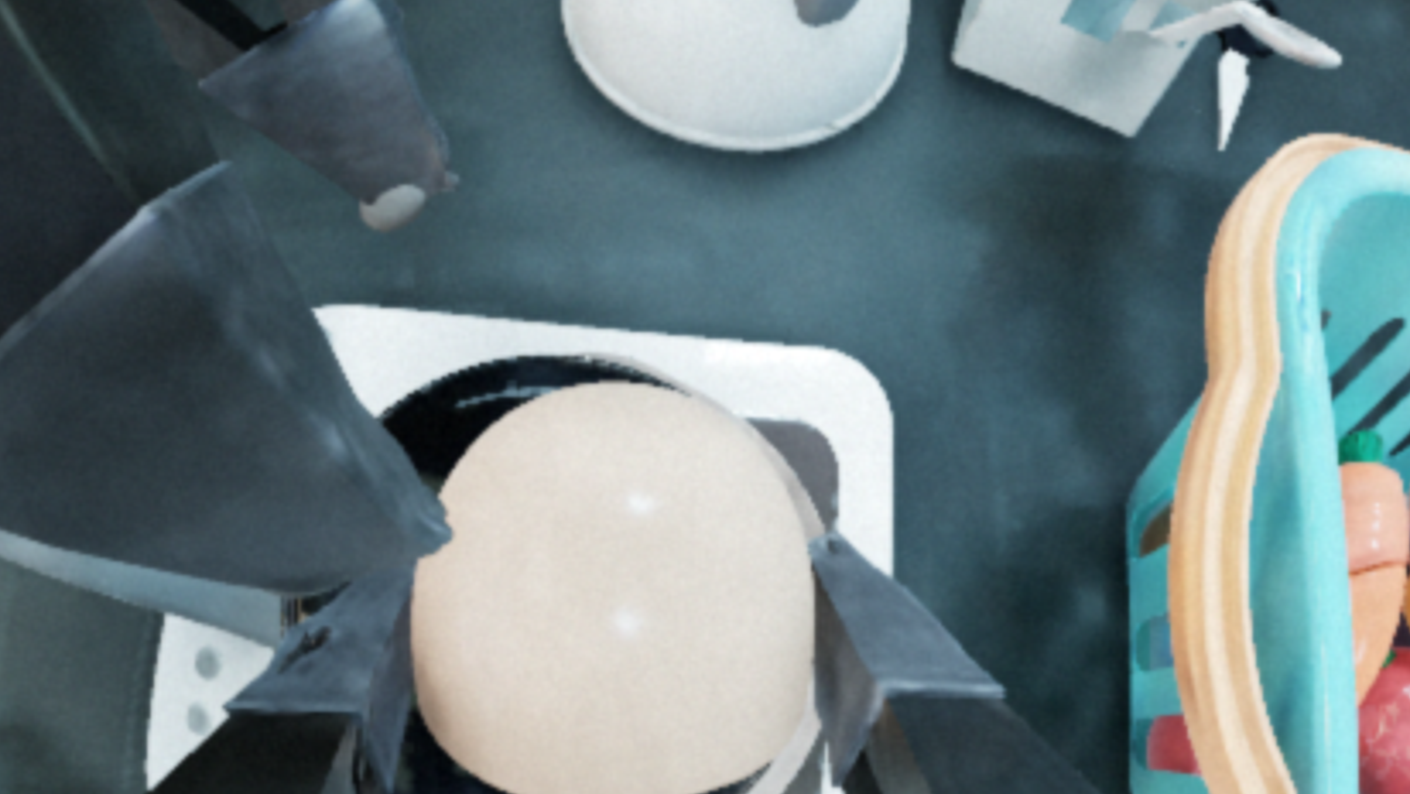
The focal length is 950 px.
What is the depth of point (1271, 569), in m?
0.133
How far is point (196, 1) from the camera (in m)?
0.113
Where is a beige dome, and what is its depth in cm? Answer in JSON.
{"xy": [614, 545], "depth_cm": 8.4}
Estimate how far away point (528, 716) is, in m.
0.084
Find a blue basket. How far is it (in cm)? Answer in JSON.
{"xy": [1356, 210], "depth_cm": 15.7}
